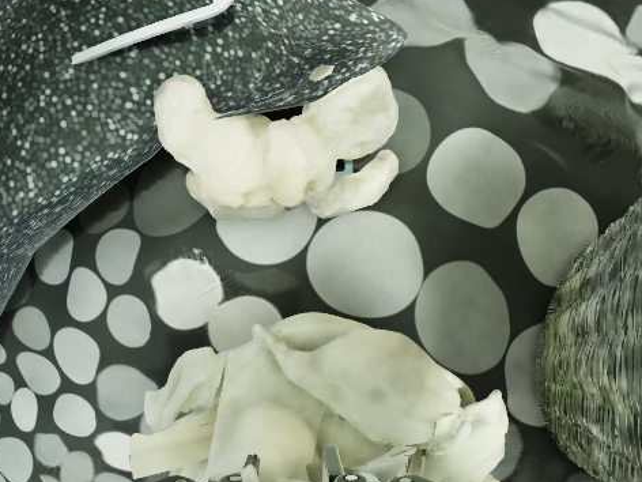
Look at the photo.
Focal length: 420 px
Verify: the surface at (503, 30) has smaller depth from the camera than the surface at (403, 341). No.
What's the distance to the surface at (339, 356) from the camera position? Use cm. 17.0
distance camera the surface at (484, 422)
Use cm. 16.3
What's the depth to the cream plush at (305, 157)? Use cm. 24.5
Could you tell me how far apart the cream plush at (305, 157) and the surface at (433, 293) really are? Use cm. 12.6
